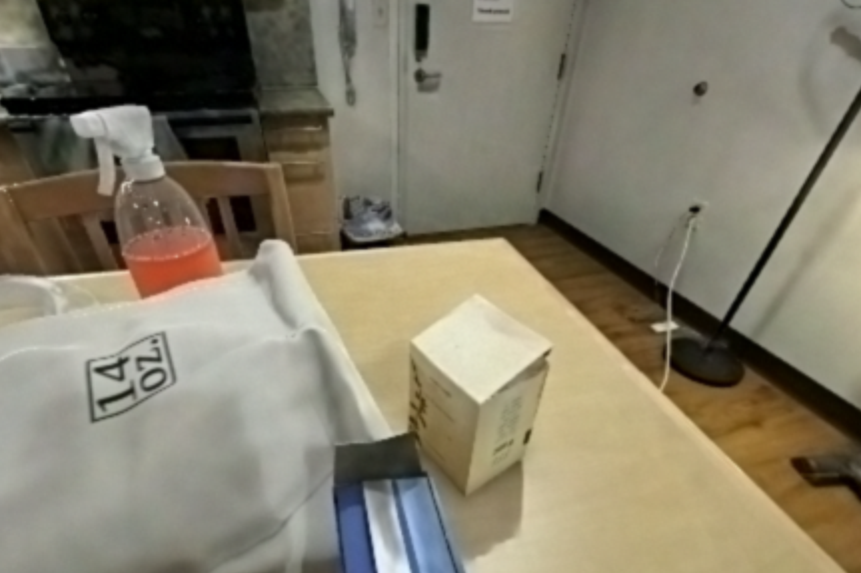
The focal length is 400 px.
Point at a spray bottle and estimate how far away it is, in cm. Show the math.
Position in the image: (174, 236)
Endpoints: (148, 180), (179, 285)
Span in pixels = √((179 - 148)² + (285 - 180)²) = 109 px
Physical span ≈ 9.9 cm
Distance from the camera = focal length × physical span / span in pixels = 400 × 9.9 / 109 = 36.3 cm
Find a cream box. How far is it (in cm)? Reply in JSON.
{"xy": [474, 346], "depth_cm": 29.3}
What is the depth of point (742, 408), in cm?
141.5
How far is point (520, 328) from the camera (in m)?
0.296
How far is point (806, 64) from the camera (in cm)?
128.8
